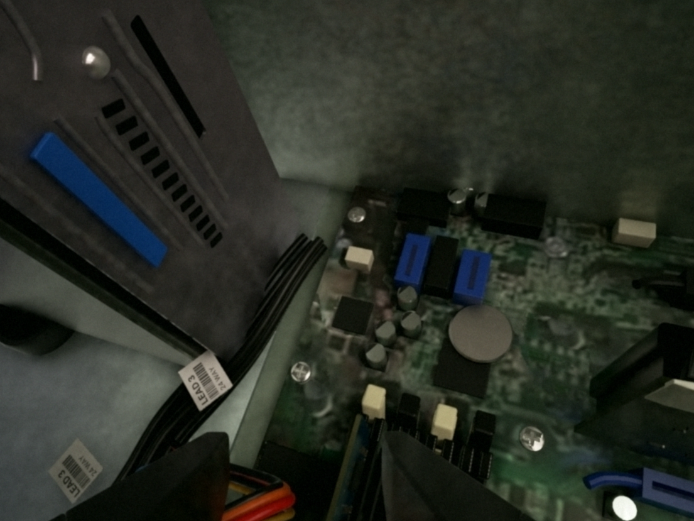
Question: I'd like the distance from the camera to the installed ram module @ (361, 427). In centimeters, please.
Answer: 12.2 cm

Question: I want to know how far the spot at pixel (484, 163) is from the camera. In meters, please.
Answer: 0.161 m

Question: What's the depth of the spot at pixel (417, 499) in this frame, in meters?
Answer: 0.064 m

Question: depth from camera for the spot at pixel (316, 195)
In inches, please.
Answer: 7.9 in

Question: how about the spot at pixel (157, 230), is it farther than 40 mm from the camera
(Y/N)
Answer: Y

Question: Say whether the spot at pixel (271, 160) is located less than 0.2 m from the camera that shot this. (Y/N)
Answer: Y

